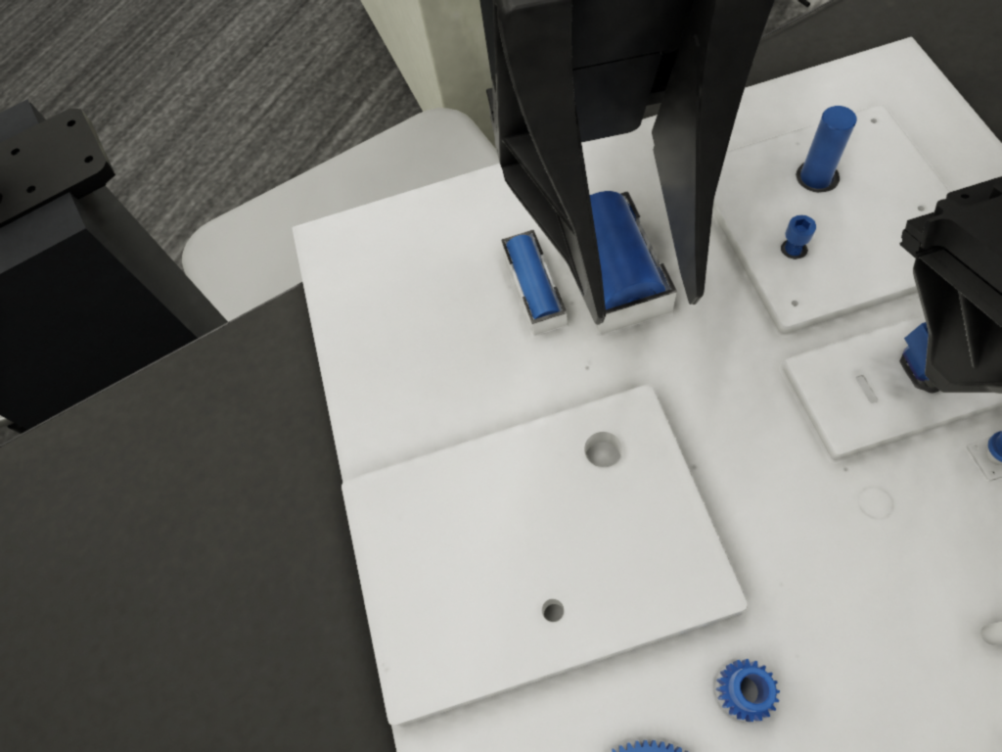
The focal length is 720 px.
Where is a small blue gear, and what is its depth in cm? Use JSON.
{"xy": [770, 693], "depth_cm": 26.6}
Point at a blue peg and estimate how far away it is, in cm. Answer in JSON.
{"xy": [831, 150], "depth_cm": 35.2}
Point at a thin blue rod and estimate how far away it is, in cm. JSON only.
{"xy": [537, 292], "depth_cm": 36.0}
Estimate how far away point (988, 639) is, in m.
0.281
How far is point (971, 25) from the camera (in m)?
0.433
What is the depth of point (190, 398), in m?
0.380
